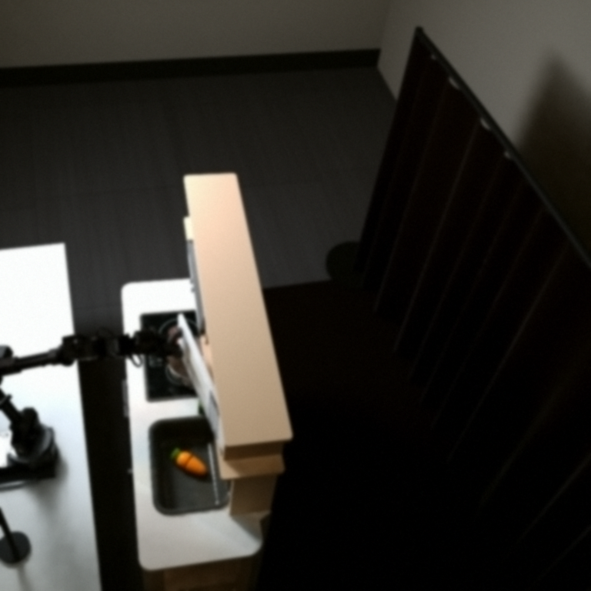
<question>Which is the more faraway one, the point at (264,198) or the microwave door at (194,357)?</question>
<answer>The point at (264,198)</answer>
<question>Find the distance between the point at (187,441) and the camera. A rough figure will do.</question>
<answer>6 ft</answer>
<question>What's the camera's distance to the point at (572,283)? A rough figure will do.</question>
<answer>6 ft</answer>
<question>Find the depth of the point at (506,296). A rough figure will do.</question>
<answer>7 ft</answer>
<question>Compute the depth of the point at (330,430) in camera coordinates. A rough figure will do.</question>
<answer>8 ft</answer>
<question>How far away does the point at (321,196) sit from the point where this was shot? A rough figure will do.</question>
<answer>11 ft</answer>
